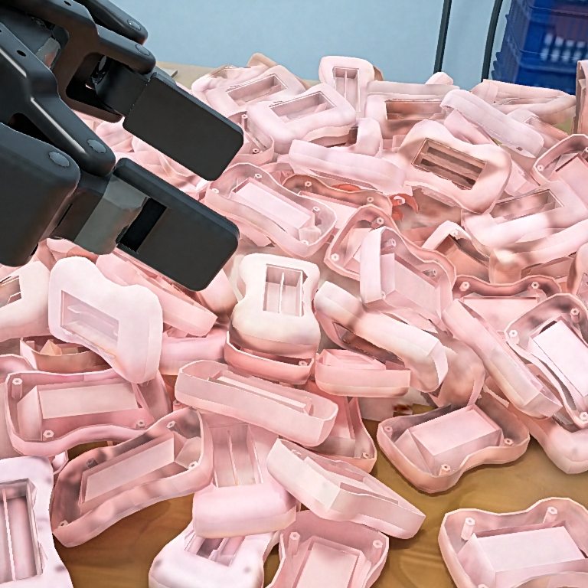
Which one is farther, camera-wise: the pink case at (321, 475) or the point at (572, 148)?
The point at (572, 148)
Measured from the camera, is the point at (353, 150) farther than the point at (107, 19)? Answer yes or no.
Yes
Between the point at (492, 105) and the point at (255, 371), which is nearer the lens?
The point at (255, 371)
What depth does the camera see the point at (61, 190) at? [millimetres] Spell it out.
One hundred sixty-five millimetres
Depth estimate for the point at (565, 516), please. [millimetres] Spell it out.
Four hundred sixteen millimetres
What is the direct line distance between the point at (492, 105) and the point at (255, 371)? [millimetres] Spell it out.
Four hundred thirty-one millimetres
